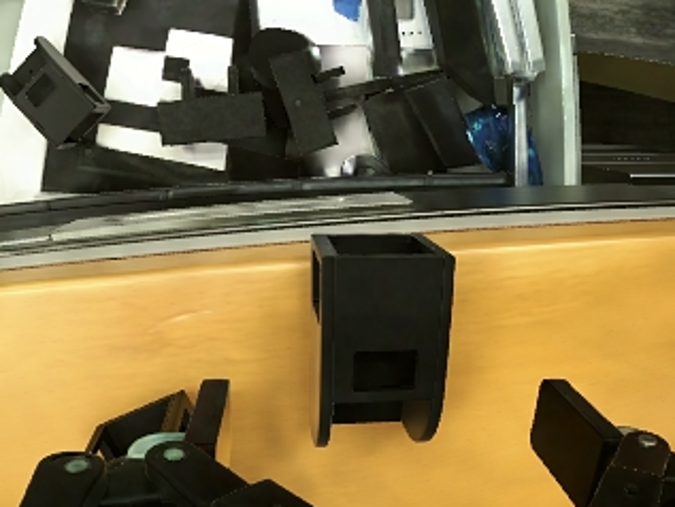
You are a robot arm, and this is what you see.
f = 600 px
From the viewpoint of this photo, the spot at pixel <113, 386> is 23.7 cm away.
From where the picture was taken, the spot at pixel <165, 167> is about 45.0 cm away.
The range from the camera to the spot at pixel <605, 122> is 122.4 cm.
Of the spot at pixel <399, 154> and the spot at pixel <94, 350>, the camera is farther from the spot at pixel <399, 154>.
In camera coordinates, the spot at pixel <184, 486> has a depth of 9.4 cm.
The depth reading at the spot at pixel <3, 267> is 25.6 cm.
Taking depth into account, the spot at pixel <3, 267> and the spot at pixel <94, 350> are 7.3 cm apart.
